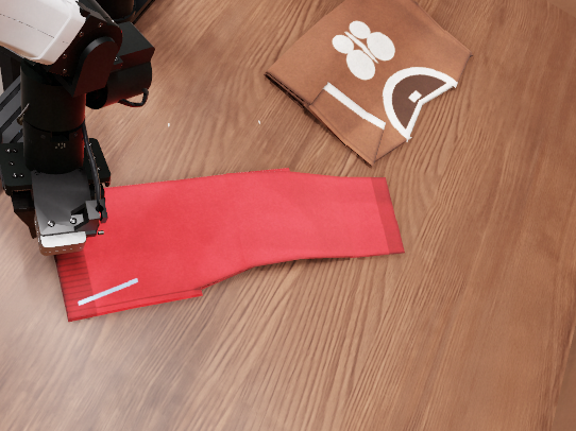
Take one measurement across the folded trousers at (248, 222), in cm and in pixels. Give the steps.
True size ≈ 45.6 cm
Edges: (55, 261), (389, 195)
Size in the image = sqrt((389 - 55)^2 + (261 - 195)^2) = 340 px
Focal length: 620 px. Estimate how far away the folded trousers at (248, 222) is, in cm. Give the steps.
Depth = focal length * true size / size in the image = 620 * 45.6 / 340 = 83.2 cm
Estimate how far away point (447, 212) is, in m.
0.880
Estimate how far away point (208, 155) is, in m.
0.817
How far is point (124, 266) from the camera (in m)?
0.717
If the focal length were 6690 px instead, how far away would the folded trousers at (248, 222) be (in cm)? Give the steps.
Depth = focal length * true size / size in the image = 6690 * 45.6 / 340 = 897.2 cm
